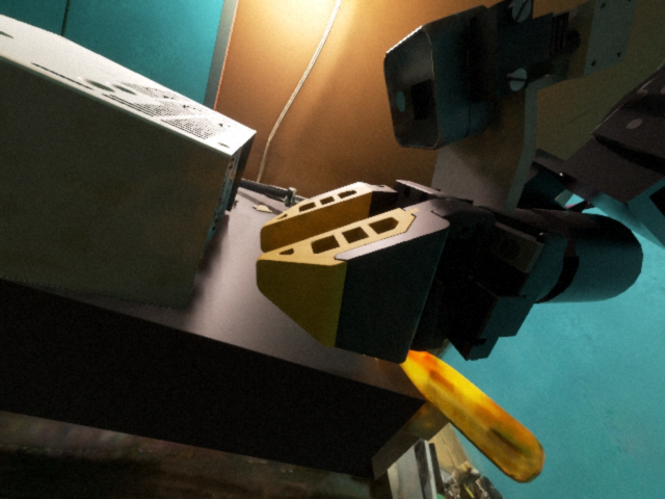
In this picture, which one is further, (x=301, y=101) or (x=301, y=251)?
(x=301, y=101)

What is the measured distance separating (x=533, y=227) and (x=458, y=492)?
2.094ft

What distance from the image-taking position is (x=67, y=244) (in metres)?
0.100

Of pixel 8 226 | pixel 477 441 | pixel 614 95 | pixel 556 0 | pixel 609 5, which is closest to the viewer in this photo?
pixel 609 5

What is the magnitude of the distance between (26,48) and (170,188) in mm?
76

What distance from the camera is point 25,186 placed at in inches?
3.45

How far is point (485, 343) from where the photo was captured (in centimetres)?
9.9

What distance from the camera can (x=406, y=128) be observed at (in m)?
0.116

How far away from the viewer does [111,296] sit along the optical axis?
4.52 inches

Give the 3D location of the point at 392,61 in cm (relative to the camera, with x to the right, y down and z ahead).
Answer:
(2.7, -8.4, 10.7)

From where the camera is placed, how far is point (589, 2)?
7.0 cm

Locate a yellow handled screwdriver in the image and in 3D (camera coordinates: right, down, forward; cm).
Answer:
[458, 397], at (7.1, 8.3, 13.5)

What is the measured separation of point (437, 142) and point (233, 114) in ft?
1.659

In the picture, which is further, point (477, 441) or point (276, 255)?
point (477, 441)

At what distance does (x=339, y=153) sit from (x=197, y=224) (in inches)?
18.47

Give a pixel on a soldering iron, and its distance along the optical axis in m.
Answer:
(282,195), 0.319 m

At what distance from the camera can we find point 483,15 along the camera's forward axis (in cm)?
7.4

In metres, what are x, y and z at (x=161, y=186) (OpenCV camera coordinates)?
(-0.068, -0.025, 0.097)

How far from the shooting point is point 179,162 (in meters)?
0.094
